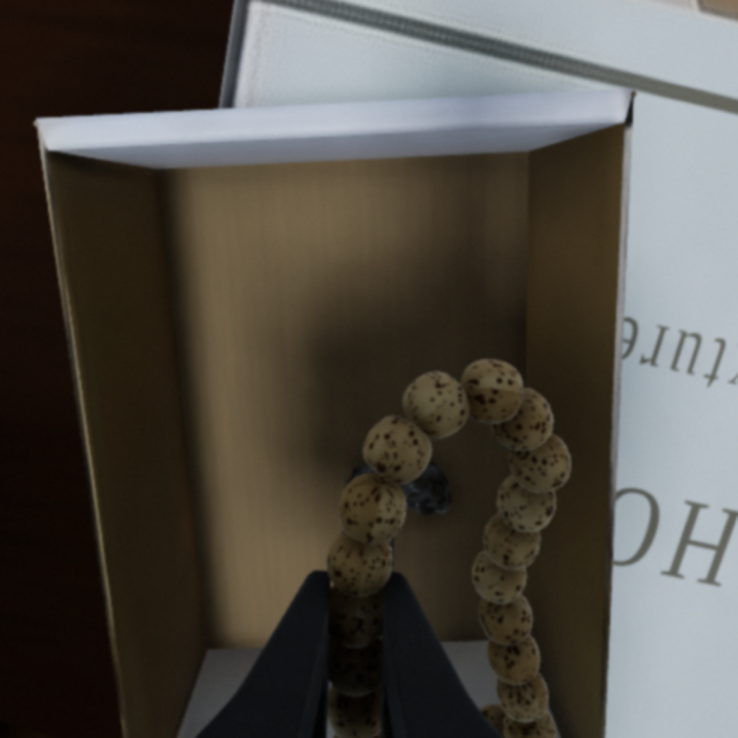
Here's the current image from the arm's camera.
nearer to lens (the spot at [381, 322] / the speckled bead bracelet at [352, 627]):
The speckled bead bracelet at [352, 627].
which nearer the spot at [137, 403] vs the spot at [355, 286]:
The spot at [137, 403].
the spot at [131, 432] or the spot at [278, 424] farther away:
The spot at [278, 424].
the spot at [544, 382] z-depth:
196 mm.
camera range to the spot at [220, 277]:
207 mm.
